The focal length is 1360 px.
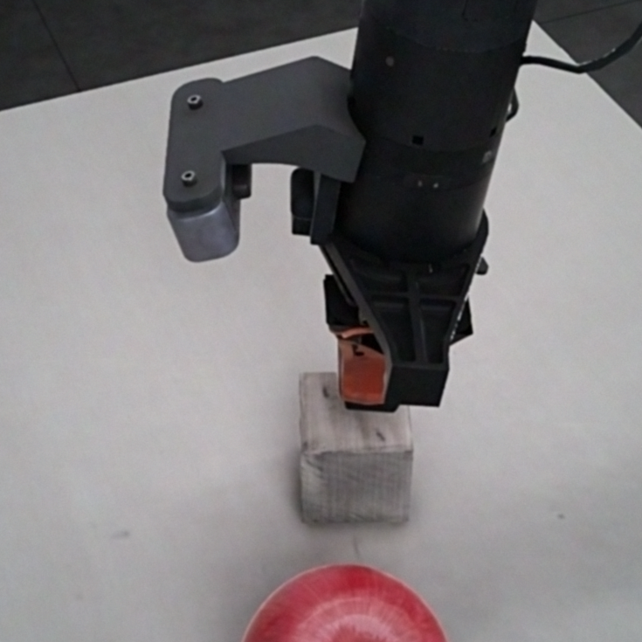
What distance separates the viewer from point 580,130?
2.700 feet

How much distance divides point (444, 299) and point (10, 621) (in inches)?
9.34

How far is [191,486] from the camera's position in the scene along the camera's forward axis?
625 mm

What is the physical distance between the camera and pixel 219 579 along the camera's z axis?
0.588 metres

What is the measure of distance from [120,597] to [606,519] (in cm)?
21.8

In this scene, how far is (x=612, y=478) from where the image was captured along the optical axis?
62.8cm

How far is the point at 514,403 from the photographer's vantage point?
2.173 feet

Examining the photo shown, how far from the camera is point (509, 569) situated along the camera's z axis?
1.941ft

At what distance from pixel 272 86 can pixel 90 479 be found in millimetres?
228

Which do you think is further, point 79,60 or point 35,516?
point 79,60

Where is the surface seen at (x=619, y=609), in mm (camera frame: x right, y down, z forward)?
(126, 121, 577)

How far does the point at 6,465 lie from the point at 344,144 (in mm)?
259

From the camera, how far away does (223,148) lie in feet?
1.551

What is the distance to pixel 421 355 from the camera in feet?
1.521

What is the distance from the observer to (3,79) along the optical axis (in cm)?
219.9

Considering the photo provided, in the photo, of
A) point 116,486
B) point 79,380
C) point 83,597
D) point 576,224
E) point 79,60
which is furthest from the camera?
point 79,60

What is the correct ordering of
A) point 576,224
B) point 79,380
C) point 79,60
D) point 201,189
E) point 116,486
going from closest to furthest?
point 201,189, point 116,486, point 79,380, point 576,224, point 79,60

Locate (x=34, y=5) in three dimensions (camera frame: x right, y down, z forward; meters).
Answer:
(-0.500, -0.551, 2.365)

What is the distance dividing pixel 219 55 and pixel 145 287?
158.3 centimetres

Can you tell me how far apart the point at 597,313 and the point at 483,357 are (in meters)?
0.070

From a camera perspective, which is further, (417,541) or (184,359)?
(184,359)

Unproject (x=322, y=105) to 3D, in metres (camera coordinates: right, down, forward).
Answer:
(0.001, -0.075, 0.474)

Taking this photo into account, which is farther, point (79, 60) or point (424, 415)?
point (79, 60)
